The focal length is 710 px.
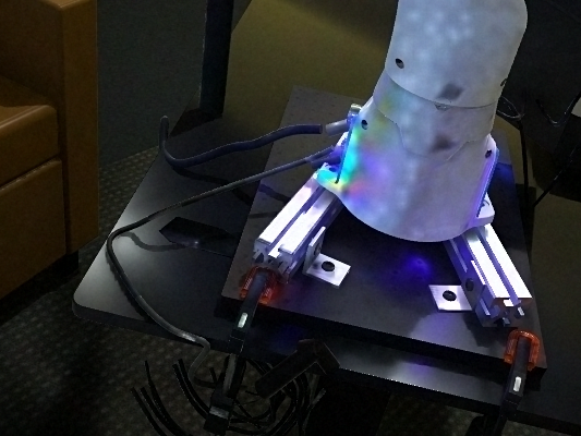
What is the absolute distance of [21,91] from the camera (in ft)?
4.613

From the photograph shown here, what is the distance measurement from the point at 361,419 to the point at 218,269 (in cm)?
23.8

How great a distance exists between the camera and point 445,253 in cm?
77.7

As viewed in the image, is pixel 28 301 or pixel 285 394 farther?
pixel 28 301

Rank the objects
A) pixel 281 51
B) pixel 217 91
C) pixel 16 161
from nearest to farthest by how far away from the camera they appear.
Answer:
pixel 217 91, pixel 281 51, pixel 16 161

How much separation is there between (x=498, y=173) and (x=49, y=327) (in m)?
1.089

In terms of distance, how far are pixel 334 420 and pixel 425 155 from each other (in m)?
0.329

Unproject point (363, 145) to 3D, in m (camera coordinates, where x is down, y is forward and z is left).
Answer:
(-0.070, 0.690, -0.071)

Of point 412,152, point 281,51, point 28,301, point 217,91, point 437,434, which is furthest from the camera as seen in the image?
point 28,301

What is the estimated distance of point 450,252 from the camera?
0.765m

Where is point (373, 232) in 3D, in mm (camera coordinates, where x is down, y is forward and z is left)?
(16, 786, -91)

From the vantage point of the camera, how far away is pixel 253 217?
77.4 cm

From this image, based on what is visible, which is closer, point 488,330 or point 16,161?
point 488,330

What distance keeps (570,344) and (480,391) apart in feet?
0.434

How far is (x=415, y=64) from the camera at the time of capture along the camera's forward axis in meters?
0.615

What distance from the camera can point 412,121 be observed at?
2.102 feet

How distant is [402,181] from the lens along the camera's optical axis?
26.43 inches

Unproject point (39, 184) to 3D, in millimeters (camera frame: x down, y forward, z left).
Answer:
(-67, 1447, 508)

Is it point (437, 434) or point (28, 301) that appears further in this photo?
point (28, 301)

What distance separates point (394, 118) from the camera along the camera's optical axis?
0.652 m

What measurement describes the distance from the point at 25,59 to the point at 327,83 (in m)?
0.650

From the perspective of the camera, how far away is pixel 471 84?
61.0 cm

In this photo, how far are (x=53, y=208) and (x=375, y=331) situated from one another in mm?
1040
